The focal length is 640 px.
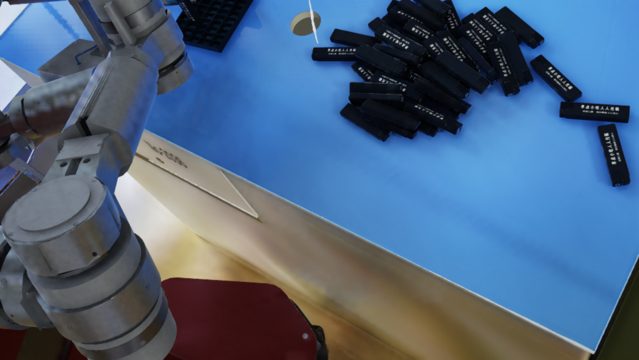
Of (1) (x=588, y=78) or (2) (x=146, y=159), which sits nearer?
(1) (x=588, y=78)

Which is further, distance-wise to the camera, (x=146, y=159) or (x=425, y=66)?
(x=146, y=159)

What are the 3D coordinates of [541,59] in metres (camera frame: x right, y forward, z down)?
(0.288, 0.822, -0.156)

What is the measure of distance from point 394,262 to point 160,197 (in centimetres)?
95.2

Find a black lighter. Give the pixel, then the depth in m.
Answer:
(523, 30), 0.850 m

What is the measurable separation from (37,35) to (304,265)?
64.9cm

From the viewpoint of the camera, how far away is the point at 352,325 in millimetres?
1639

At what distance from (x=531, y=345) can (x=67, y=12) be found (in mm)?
951

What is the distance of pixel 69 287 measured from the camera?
1.434 feet

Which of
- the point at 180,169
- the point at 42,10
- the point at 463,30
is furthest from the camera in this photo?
the point at 42,10

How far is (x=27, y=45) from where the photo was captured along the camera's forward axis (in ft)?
3.722

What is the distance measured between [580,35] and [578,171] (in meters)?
0.204

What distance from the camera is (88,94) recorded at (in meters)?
0.536

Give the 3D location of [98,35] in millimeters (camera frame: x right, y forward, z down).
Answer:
(-232, 668, -152)

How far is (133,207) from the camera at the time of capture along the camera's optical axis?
2047mm

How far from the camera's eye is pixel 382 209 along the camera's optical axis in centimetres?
79.8

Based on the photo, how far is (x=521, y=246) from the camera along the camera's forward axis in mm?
728

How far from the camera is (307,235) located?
3.229ft
